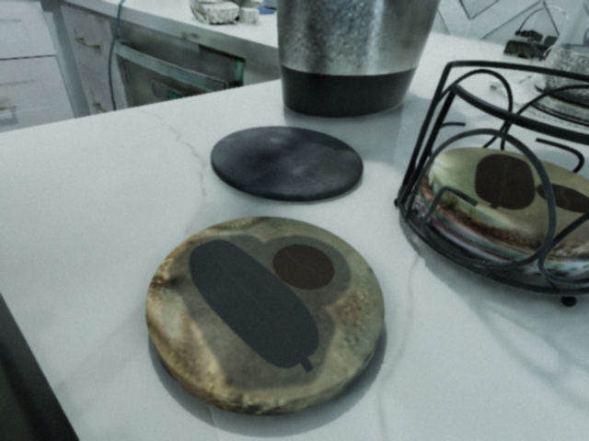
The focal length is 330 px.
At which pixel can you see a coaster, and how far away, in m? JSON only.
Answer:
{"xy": [254, 291], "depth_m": 0.135}

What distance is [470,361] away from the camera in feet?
0.420

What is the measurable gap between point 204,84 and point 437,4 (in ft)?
1.860

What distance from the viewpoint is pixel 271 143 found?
0.256 m

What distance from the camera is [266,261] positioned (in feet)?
0.489

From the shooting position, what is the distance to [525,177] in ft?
0.613

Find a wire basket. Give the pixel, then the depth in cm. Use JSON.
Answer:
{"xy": [558, 131], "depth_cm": 11.1}

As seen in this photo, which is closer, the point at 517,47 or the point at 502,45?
the point at 517,47

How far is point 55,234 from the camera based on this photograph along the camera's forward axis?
16.5cm

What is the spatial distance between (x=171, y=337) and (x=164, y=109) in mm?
257

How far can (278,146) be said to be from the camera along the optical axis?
0.253m

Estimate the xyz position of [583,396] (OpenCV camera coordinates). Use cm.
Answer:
(10.5, 6.4, 12.1)

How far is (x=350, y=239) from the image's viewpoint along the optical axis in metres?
0.181

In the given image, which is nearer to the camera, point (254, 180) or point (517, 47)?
point (254, 180)

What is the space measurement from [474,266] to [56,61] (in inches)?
67.46

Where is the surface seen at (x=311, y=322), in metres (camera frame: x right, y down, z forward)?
(0.006, 0.039, 0.125)

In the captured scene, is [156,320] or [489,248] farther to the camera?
[489,248]

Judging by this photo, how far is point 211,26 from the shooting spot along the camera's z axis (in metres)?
0.748

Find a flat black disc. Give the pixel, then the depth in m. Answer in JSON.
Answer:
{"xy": [291, 177], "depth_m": 0.217}

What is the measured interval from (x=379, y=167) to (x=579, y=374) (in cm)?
16.7
